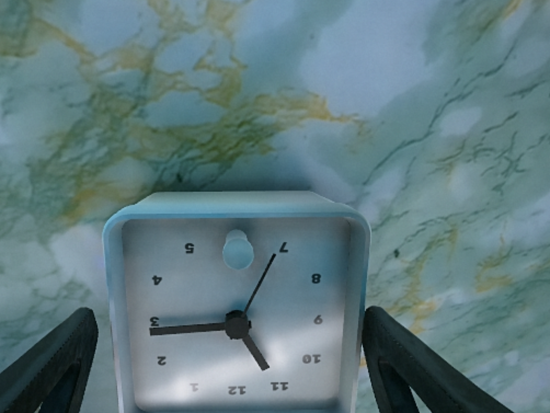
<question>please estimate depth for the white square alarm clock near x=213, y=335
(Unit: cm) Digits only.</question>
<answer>10.3</answer>
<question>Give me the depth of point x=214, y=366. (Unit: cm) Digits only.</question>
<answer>10.6</answer>
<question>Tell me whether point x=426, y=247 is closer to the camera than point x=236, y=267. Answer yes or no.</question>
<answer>no</answer>
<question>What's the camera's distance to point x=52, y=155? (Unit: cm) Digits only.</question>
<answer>11.2</answer>
